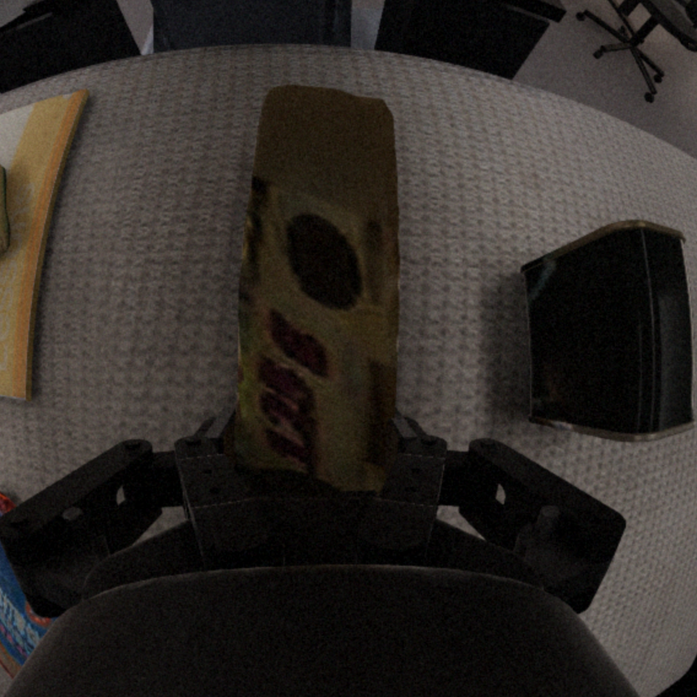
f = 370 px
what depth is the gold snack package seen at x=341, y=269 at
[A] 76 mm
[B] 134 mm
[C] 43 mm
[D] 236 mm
[B]
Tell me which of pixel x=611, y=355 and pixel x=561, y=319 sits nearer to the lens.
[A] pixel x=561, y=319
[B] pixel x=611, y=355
[B]
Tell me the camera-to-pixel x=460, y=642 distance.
18 mm.
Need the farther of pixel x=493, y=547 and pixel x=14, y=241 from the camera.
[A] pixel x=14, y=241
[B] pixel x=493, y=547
[A]
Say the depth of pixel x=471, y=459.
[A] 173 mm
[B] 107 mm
[B]
